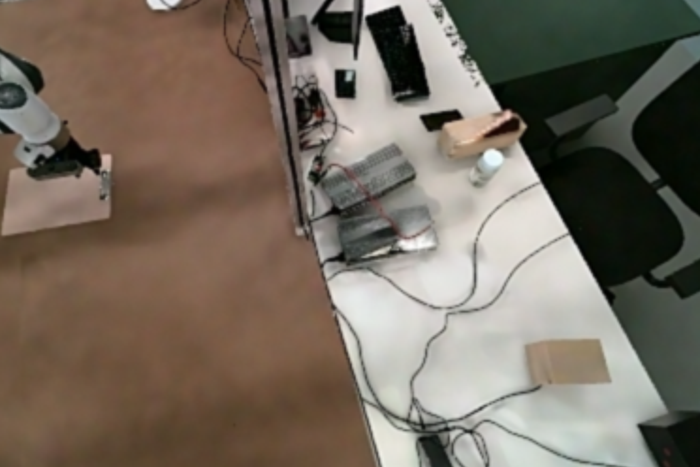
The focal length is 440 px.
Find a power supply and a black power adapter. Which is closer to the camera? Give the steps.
Power supply: at (375, 166), depth ≈ 130.7 cm
Black power adapter: at (429, 449), depth ≈ 101.0 cm
Depths: 101.0 < 130.7
Answer: black power adapter
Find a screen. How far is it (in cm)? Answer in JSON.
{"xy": [343, 27], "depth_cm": 159.0}
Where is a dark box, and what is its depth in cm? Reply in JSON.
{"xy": [684, 434], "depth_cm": 95.8}
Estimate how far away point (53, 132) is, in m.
1.031
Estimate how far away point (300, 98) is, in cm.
145.1
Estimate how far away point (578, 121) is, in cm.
146.3
